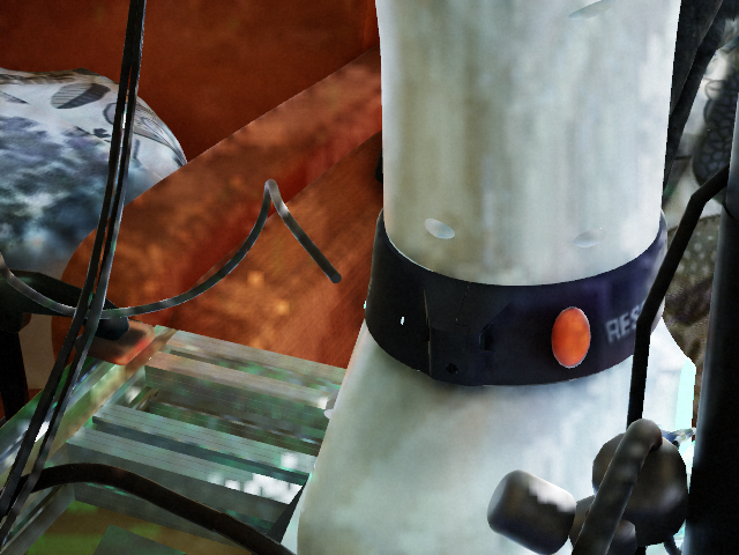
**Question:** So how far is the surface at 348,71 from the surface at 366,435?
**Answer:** approximately 0.903 m

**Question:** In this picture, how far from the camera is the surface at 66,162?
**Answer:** approximately 1.324 m

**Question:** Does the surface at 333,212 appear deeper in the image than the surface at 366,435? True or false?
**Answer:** true

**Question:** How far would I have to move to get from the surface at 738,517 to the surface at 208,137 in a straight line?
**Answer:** approximately 1.238 m

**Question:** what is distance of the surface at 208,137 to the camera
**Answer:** approximately 1.571 m

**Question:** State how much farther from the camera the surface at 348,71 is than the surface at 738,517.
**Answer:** approximately 1.035 m

